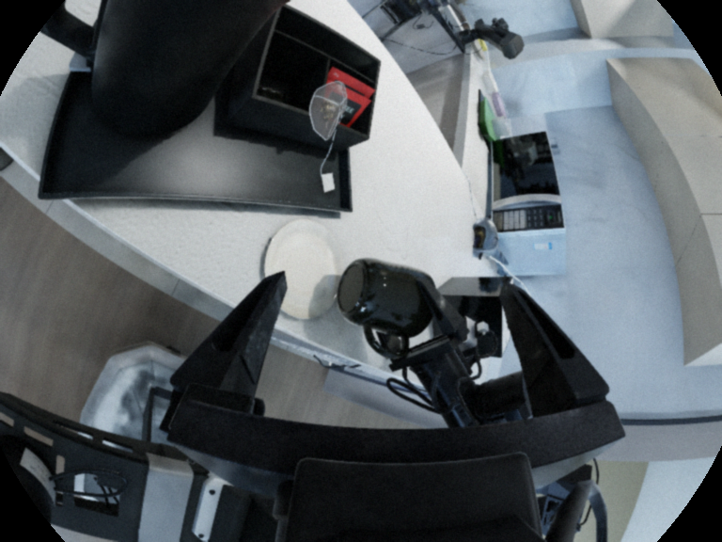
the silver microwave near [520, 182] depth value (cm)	85
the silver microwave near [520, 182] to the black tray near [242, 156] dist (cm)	95
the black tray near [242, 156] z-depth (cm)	25
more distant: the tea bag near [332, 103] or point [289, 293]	point [289, 293]
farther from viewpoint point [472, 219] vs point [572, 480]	point [472, 219]
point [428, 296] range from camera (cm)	30
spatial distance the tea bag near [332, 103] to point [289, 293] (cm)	21
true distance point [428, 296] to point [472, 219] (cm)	59
